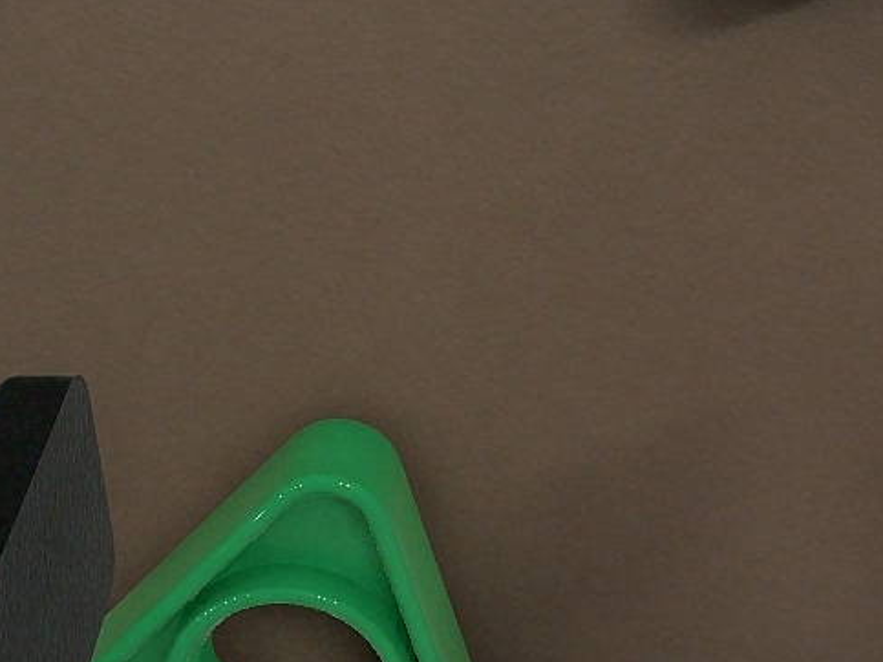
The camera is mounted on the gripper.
Based on the wrist camera, what up or down move of the end effector aligns it with the spot at (304, 598), in centimetres? Use signs: + is down.
=> +4.2
What translation of the gripper, in its own frame, lands the fingertips on the spot at (446, 491), in centimetres? Use signs: + is left and down and forward.
=> [+0.8, +3.9, +3.9]
how far ahead of the gripper tips is the spot at (304, 598) along its axis
(Unit: centimetres)
=> 2.4
I need to line up with the spot at (304, 598). How far sideways, in centimetres? Count left as positive.
=> +2.2
